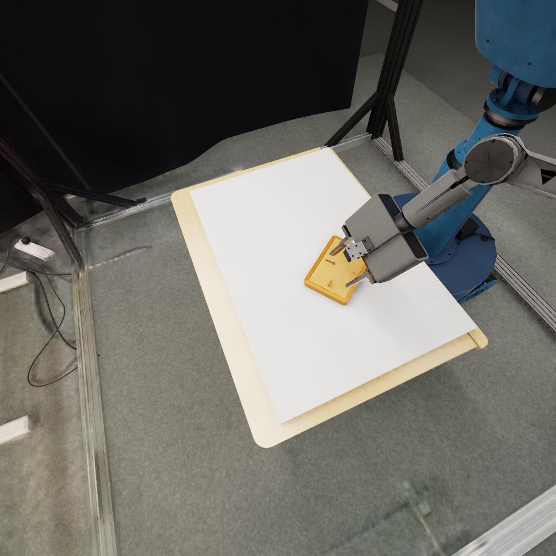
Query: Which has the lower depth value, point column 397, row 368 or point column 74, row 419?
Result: point column 397, row 368
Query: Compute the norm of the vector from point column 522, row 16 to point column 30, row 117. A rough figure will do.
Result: about 1.9 m
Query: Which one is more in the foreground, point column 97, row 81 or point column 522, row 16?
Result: point column 522, row 16
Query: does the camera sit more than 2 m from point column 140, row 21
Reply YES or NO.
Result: NO
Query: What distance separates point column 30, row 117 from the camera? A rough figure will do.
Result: about 1.4 m
